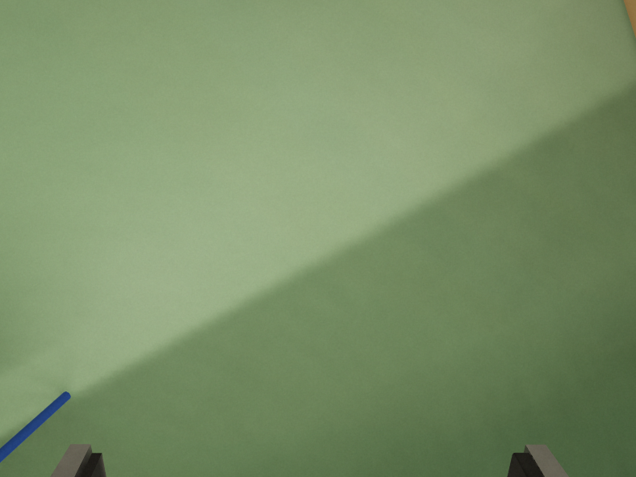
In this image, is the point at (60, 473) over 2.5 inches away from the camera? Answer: yes
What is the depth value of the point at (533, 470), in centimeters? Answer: about 9.5 centimeters
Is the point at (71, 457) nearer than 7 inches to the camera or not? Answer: yes
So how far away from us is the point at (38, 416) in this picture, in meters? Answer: about 1.022 meters
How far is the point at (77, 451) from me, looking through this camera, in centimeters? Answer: about 9.3 centimeters
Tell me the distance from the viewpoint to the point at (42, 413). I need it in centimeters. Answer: about 103.3 centimeters
